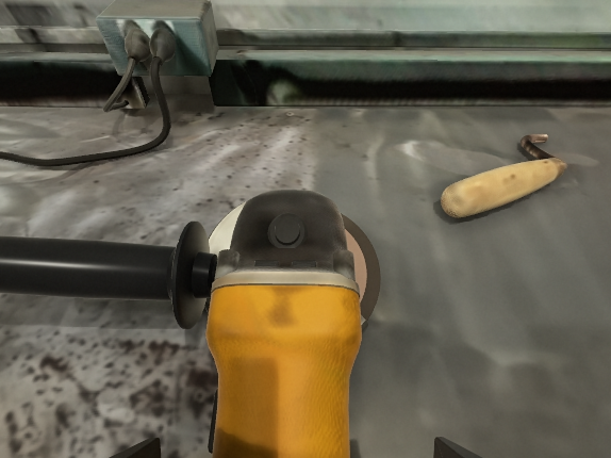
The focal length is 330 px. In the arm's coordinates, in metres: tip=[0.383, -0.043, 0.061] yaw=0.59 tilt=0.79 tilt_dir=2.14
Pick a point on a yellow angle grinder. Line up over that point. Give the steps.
Yellow angle grinder: pixel (289, 255)
Going straight down, the gripper lands at: (297, 456)
Gap right in the picture: about -0.005 m
Gap up in the picture: about 0.080 m
Picture right, in the arm's axes = (cos(yaw), sin(yaw)) = (cos(0.59), sin(0.59)) = (0.831, 0.556)
Picture up, in the arm's axes = (-sin(yaw), cos(yaw)) = (-0.556, 0.831)
Move = gap right * picture right + gap up * picture up = -0.005 * (0.831, 0.556) + 0.080 * (-0.556, 0.831) = (-0.049, 0.064) m
New position = tip + move = (0.383, -0.043) + (-0.049, 0.064) = (0.334, 0.021) m
Length of the move = sqrt((-0.049)^2 + 0.064^2) = 0.081 m
Lined up to begin with (within 0.02 m)? 0.081 >= 0.02, so no
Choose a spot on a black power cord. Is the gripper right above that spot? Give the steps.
Black power cord: pixel (18, 159)
Going straight down, the gripper lands at: (297, 456)
Gap right in the picture: about -0.279 m
Gap up in the picture: about 0.259 m
Picture right, in the arm's axes = (cos(yaw), sin(yaw)) = (cos(0.59), sin(0.59)) = (0.831, 0.556)
Picture up, in the arm's axes = (-sin(yaw), cos(yaw)) = (-0.556, 0.831)
Move = gap right * picture right + gap up * picture up = -0.279 * (0.831, 0.556) + 0.259 * (-0.556, 0.831) = (-0.376, 0.060) m
New position = tip + move = (0.383, -0.043) + (-0.376, 0.060) = (0.007, 0.017) m
Length of the move = sqrt((-0.376)^2 + 0.060^2) = 0.381 m
Lined up (within 0.02 m)? 0.381 >= 0.02, so no
